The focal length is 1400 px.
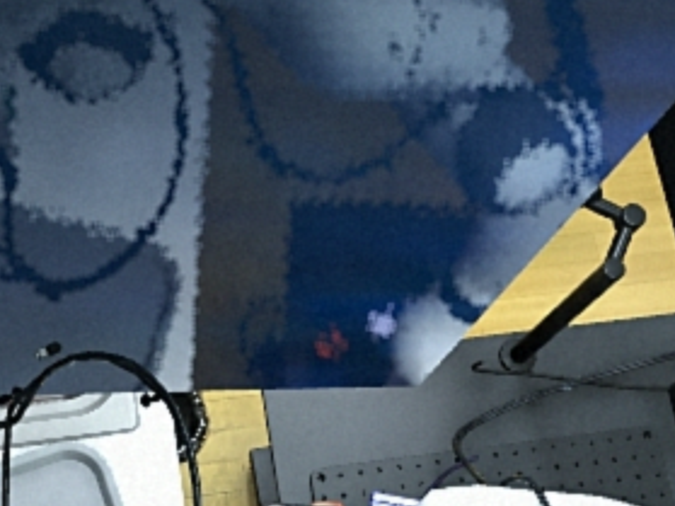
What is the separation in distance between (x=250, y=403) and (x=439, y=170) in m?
1.948

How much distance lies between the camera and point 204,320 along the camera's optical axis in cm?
98.1

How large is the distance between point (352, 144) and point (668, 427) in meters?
1.301

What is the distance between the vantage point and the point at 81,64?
592mm

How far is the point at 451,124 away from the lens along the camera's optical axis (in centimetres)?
68.6

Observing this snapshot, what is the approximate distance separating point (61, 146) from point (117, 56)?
100 millimetres

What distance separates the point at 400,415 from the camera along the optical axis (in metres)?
1.846

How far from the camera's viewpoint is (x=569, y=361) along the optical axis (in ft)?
6.251

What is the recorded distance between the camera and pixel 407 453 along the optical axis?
1831mm

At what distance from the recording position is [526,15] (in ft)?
1.919

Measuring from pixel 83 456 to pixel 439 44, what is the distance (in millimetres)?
1199

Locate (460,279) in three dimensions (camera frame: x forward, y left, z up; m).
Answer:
(0.930, -0.080, -0.017)

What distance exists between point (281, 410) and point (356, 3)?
51.15 inches

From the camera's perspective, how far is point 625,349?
6.308ft

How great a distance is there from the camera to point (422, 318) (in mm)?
1013

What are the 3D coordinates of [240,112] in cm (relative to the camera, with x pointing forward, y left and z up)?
(65.3, 4.5, 6.6)

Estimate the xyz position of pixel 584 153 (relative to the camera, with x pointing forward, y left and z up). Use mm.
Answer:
(736, -126, 51)
